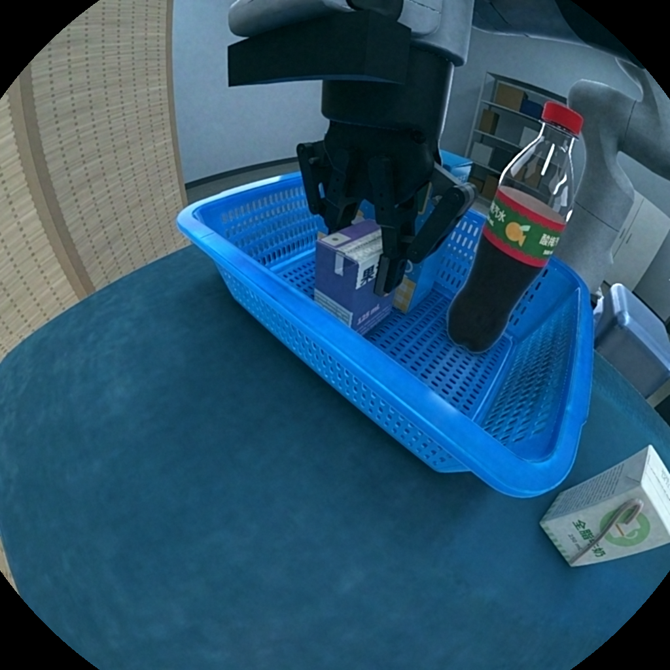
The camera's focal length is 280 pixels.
Is the surface at column 118, row 156 less than 30 centimeters out from the lens? Answer yes or no.
Answer:
no
Is the blue basket at column 423, row 409 less than 20 centimeters out from the lens? Answer yes or no.
Answer:
yes
Is the cola bottle at column 529, row 237 less than 35 centimeters out from the lens? Answer yes or no.
Answer:
yes
Is the surface at column 231, row 240 less than 58 centimeters out from the lens? Answer yes or no.
Answer:
yes
Is the surface at column 119, row 173 less than 100 centimeters out from the lens? Answer yes or no.
Answer:
yes
Is the surface at column 503, row 424 less than 34 centimeters out from the lens? Answer yes or no.
Answer:
yes
From the camera's point of view, is the surface at column 139, row 493 more than 10 centimeters away? Answer yes or no.
Answer:
yes
Please determine whether the surface at column 306, row 447 is closer to the camera than the surface at column 301, row 530. Answer yes or no.
Answer:
no
